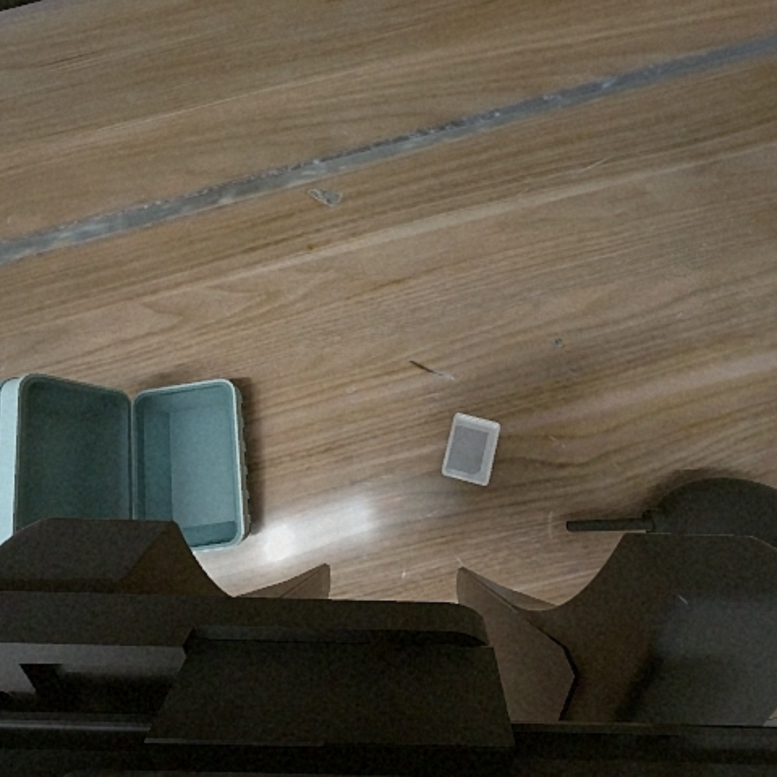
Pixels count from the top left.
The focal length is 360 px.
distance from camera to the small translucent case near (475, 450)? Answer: 10 inches
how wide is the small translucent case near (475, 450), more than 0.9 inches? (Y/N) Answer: Y
